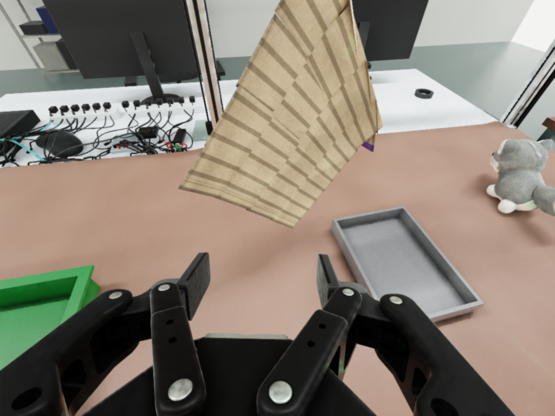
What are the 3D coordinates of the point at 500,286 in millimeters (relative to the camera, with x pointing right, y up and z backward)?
(508, -178, -571)

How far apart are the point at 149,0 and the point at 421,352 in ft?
4.49

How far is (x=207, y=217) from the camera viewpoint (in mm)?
721

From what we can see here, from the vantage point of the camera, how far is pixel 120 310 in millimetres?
103

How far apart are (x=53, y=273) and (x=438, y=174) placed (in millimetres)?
1096

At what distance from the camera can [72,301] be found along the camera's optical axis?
482 millimetres

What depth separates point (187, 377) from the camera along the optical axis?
0.07 m

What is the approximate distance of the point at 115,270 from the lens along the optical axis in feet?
1.98

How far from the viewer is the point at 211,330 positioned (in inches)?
20.01

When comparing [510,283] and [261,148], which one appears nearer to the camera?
[261,148]

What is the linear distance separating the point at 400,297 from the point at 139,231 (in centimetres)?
72.5

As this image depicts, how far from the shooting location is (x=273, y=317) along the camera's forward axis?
1.724 feet

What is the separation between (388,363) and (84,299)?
24.32 inches

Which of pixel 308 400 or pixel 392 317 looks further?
pixel 392 317

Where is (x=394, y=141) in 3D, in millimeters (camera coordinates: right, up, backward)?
(466, 266, -997)

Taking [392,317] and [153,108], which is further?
[153,108]

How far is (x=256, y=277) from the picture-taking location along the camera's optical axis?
0.59 meters
